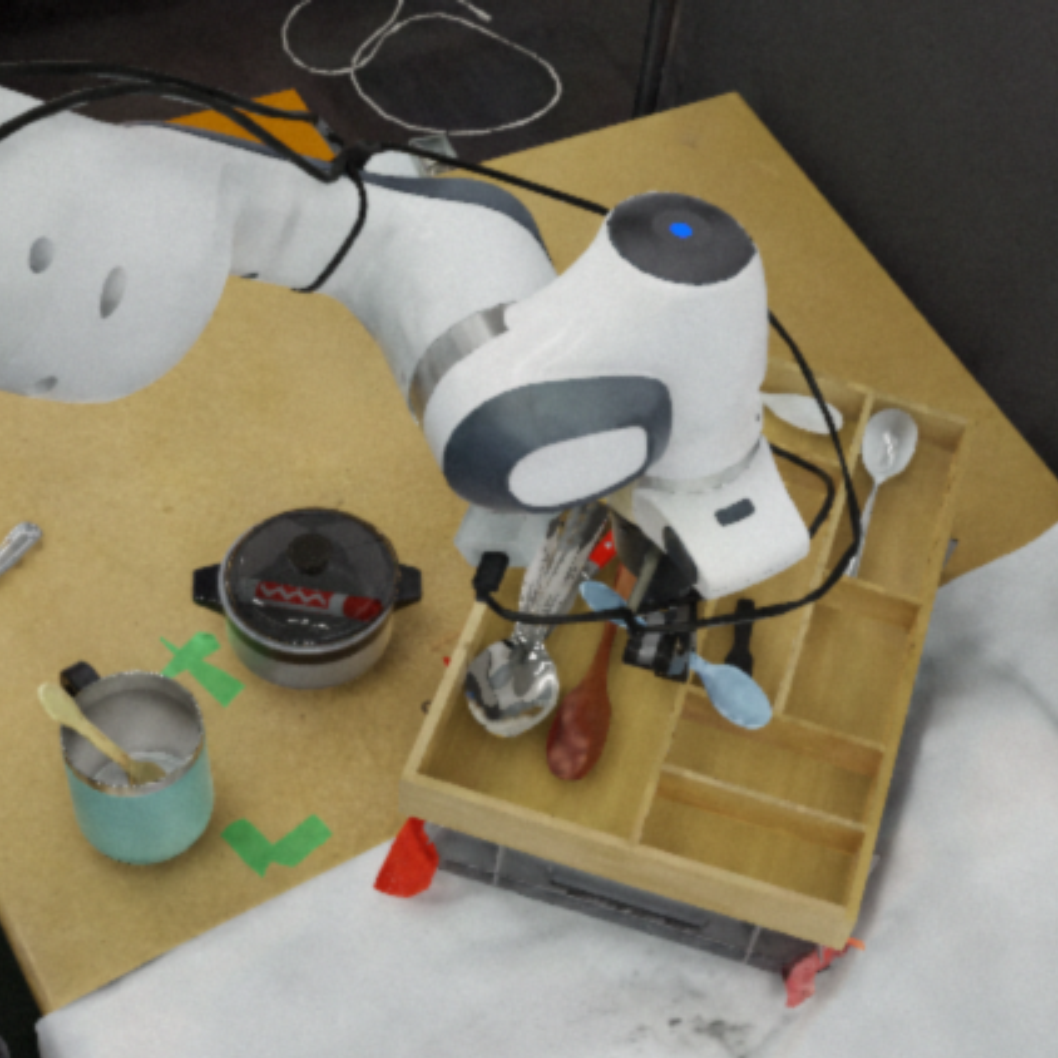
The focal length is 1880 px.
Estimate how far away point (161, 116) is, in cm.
267.1
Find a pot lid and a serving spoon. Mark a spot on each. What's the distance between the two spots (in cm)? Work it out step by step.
Pot lid: at (324, 550), depth ~ 133.4 cm
Serving spoon: at (497, 690), depth ~ 125.2 cm
Difference in the image plane ~ 16.7 cm
Depth difference = 133.4 - 125.2 = 8.2 cm
Straight-line distance = sqrt(difference in the image plane**2 + depth difference**2) = sqrt(16.7**2 + 8.2**2) = 18.6 cm
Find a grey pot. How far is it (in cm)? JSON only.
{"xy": [309, 675], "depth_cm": 135.2}
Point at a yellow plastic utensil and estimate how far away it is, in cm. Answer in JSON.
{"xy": [48, 693], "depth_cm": 118.5}
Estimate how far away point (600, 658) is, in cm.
128.5
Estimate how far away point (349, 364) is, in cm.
155.4
